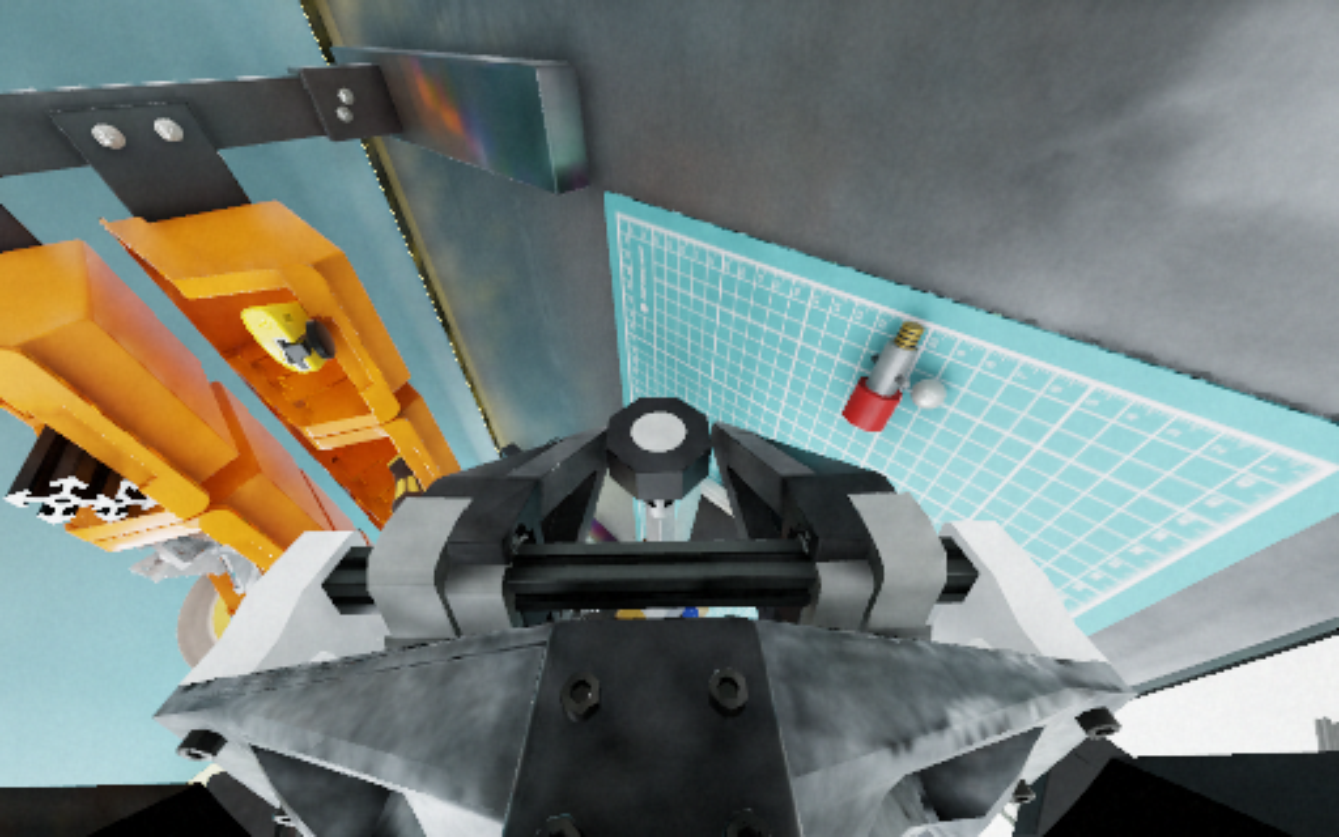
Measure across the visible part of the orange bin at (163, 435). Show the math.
True span ≈ 17.4 cm
Edges: (28, 248), (174, 522)
Apparent span = √((174 − 28)² + (522 − 248)²) = 310 px
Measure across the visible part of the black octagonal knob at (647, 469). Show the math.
True span ≈ 3.6 cm
Edges: (610, 469), (708, 469)
Apparent span = 708 − 610 = 98 px
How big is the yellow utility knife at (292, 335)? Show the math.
True span ≈ 3.9 cm
Edges: (263, 306), (321, 364)
Apparent span = √((321 − 263)² + (364 − 306)²) = 82 px
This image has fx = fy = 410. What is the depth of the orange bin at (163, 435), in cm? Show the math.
Depth = focal length × true span ÷ apparent span = 410 × 17.4 ÷ 310 = 23.0 cm
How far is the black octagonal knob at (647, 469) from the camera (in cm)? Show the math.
Depth = focal length × true span ÷ apparent span = 410 × 3.6 ÷ 98 = 15.1 cm
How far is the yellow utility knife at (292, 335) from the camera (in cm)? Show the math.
Depth = focal length × true span ÷ apparent span = 410 × 3.9 ÷ 82 = 19.5 cm
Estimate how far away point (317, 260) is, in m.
0.222
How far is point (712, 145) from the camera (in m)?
0.183
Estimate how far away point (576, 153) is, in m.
0.233
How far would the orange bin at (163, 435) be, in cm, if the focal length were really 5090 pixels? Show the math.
Depth = focal length × true span ÷ apparent span = 5090 × 17.4 ÷ 310 = 285.7 cm
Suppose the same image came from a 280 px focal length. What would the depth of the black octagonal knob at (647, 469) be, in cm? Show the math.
Depth = focal length × true span ÷ apparent span = 280 × 3.6 ÷ 98 = 10.3 cm
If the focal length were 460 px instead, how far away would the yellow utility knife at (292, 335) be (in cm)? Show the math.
Depth = focal length × true span ÷ apparent span = 460 × 3.9 ÷ 82 = 21.9 cm
